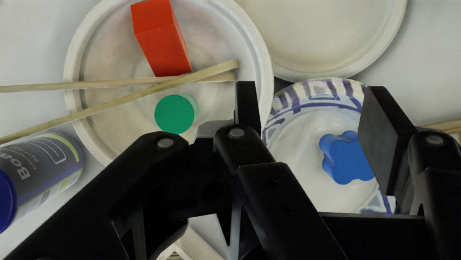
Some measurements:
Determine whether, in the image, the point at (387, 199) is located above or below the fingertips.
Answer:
below
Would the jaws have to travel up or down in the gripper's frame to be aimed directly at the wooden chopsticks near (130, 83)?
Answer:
down
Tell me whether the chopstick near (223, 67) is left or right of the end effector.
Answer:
left
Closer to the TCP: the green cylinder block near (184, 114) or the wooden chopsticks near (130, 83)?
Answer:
green cylinder block
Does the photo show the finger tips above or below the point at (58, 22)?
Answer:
below
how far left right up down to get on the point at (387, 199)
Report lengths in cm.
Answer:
10.3 right, then 16.6 down
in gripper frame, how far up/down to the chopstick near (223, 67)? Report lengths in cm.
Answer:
6.7 down
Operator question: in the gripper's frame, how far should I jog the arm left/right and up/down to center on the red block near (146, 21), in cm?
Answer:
8.7 left, then 2.2 down
